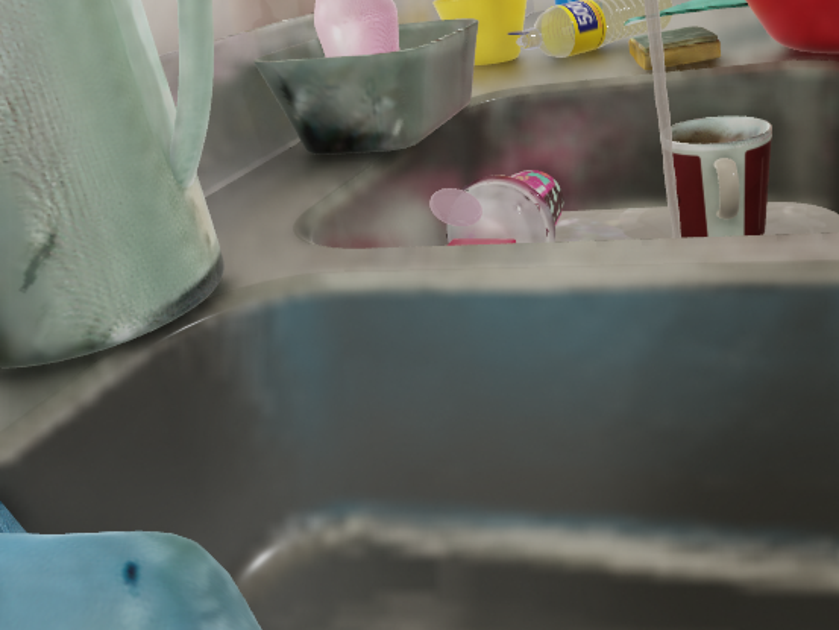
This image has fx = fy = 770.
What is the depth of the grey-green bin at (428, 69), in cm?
57.4
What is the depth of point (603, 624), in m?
0.32
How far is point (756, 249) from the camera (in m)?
0.31
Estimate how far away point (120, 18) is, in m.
0.30
